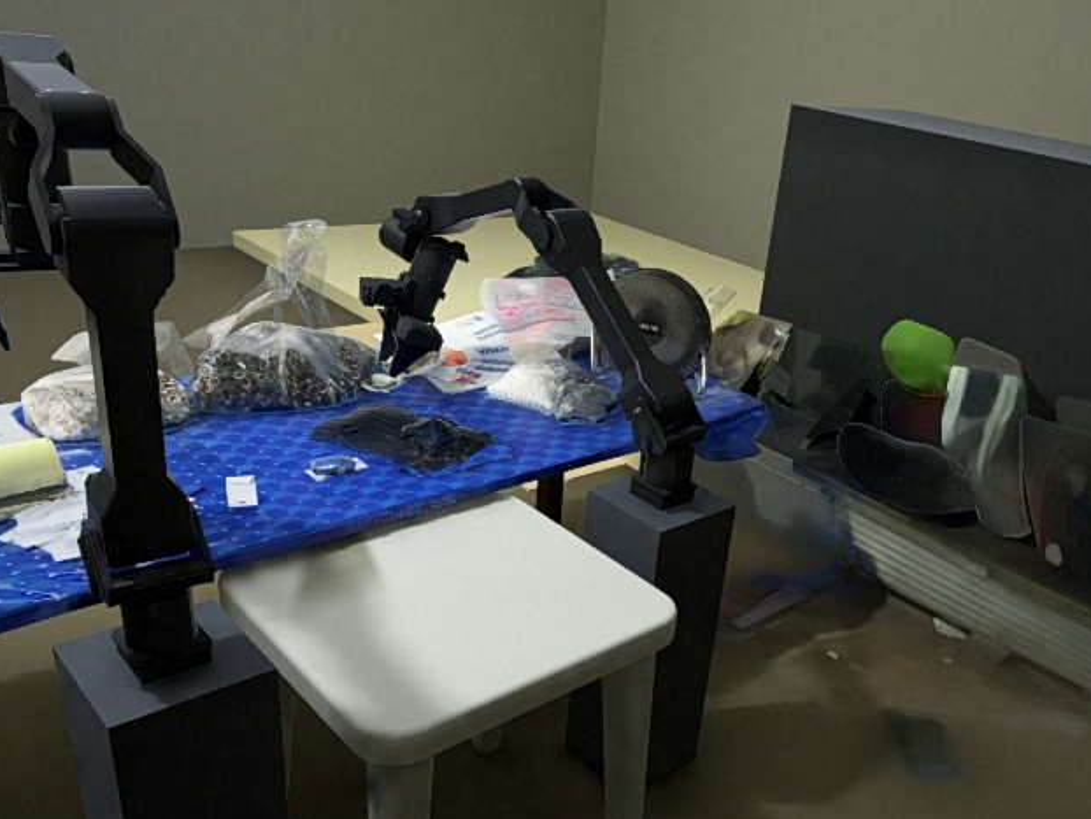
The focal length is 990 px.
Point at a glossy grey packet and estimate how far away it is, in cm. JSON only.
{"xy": [1000, 379], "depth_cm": 183.6}
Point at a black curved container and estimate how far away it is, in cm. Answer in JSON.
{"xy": [911, 469], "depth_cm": 191.8}
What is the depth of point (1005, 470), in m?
1.830
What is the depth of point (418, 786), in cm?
94.3
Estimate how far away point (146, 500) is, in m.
0.817
